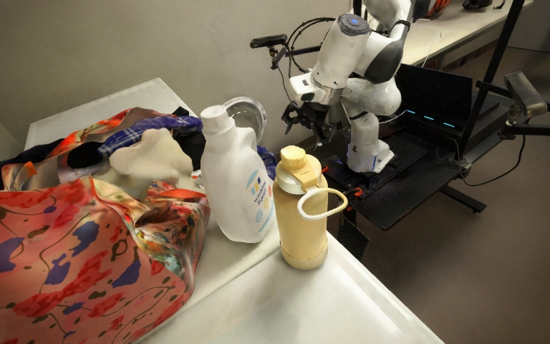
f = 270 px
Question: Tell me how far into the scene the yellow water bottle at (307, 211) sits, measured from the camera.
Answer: 0.41 m.

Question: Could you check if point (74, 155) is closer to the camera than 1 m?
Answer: Yep.

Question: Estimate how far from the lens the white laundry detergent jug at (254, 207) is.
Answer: 0.54 m.

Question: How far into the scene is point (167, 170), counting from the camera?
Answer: 0.64 m.

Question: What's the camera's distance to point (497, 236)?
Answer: 1.72 m.

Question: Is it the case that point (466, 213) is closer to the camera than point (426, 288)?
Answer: Nope.

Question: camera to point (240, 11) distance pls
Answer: 1.75 m.

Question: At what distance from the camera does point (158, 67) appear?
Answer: 1.65 m.

